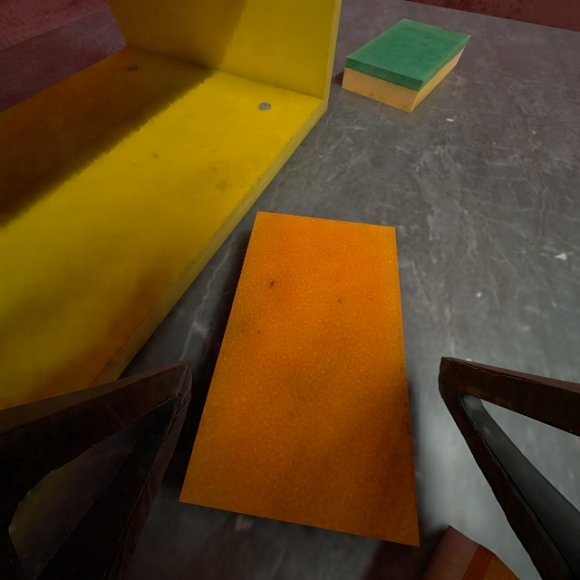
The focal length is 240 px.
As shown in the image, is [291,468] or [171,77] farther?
[171,77]

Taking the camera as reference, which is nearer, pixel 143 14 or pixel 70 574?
pixel 70 574

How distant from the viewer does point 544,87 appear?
8.99 inches

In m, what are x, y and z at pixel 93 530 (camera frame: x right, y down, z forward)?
(-0.046, 0.056, 0.056)

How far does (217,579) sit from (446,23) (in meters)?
0.53

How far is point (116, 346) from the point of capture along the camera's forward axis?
99 millimetres

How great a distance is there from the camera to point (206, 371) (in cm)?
10.7

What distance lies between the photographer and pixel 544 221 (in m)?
0.15

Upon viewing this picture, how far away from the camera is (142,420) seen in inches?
3.87

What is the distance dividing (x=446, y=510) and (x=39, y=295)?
0.612ft

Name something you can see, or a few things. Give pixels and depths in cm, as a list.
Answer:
- orange cleaning sponge (257, 452): 7.6 cm
- green cleaning sponge (403, 80): 19.2 cm

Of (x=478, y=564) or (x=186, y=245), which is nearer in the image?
(x=478, y=564)

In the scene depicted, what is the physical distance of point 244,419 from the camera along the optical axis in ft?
0.26

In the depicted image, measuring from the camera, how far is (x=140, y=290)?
0.363ft

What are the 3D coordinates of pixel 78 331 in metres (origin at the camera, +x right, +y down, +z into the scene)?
(-0.089, 0.017, 0.102)

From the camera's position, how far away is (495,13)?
349 millimetres

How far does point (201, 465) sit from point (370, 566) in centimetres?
6.6

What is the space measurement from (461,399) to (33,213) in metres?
0.22
